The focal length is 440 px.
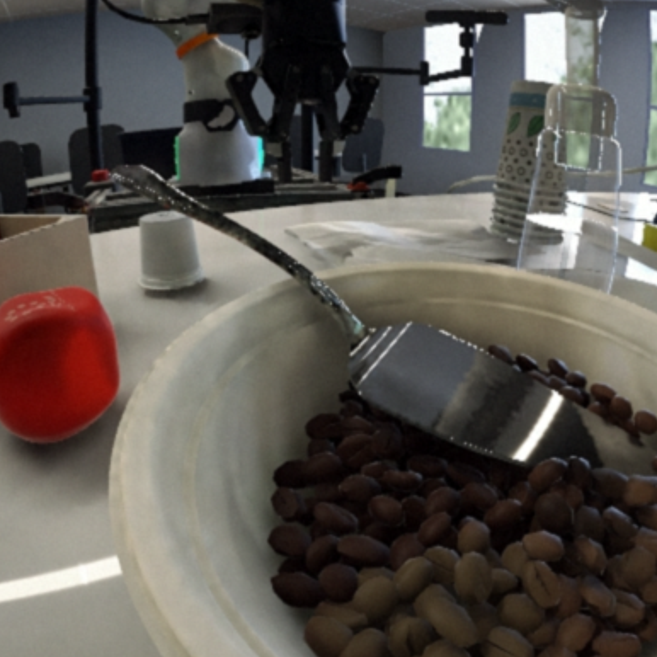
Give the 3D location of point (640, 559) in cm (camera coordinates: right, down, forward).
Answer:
(6.5, 4.8, 6.5)

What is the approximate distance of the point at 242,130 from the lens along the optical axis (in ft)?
2.154

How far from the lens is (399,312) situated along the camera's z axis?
0.149 metres

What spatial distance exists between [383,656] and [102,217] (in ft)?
2.235

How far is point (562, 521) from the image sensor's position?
77 mm

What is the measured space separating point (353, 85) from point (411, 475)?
1.163 ft

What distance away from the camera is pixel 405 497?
0.104m

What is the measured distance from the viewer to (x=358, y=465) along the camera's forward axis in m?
0.110

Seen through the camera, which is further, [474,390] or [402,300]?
[402,300]

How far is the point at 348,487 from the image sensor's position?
100mm

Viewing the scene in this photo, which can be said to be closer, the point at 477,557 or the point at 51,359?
the point at 477,557

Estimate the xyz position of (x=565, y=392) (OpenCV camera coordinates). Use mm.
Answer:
(75, 21, 123)

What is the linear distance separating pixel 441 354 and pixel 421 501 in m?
0.046

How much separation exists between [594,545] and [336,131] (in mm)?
362

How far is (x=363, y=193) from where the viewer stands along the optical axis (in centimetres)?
73.6

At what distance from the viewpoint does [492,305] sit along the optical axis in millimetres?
149

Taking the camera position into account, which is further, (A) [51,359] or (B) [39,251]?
(B) [39,251]

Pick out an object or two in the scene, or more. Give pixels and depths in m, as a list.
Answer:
- metal serving utensil [508, 421]: 0.107 m
- coffee beans [506, 644]: 0.061 m
- red rounded cube [24, 359]: 0.117 m
